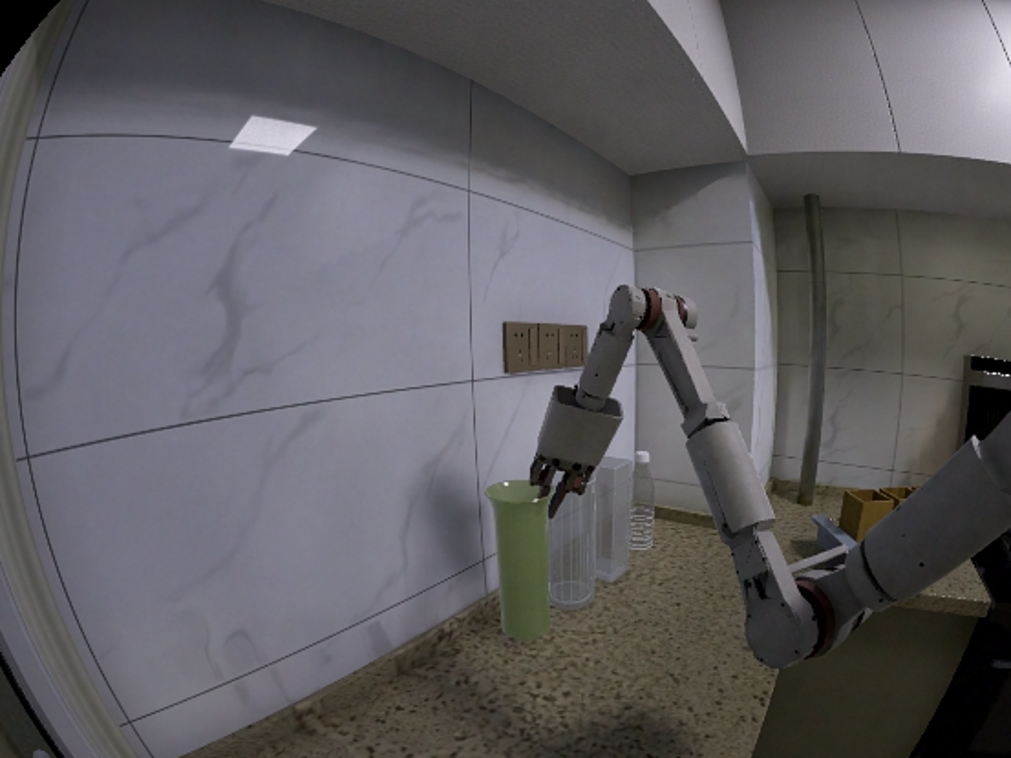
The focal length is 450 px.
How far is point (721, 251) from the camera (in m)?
0.96
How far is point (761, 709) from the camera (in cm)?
47.9
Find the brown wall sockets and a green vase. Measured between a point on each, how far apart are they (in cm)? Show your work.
Brown wall sockets: at (553, 338), depth ~ 82.8 cm
Green vase: at (521, 598), depth ~ 63.1 cm
Offset across the image ~ 42.2 cm
Depth offset = 82.8 - 63.1 = 19.7 cm
Total distance = sqrt(offset across the image**2 + depth offset**2) = sqrt(42.2**2 + 19.7**2) = 46.6 cm
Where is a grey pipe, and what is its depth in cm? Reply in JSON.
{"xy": [812, 448], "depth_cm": 115.8}
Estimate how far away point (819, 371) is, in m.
1.11
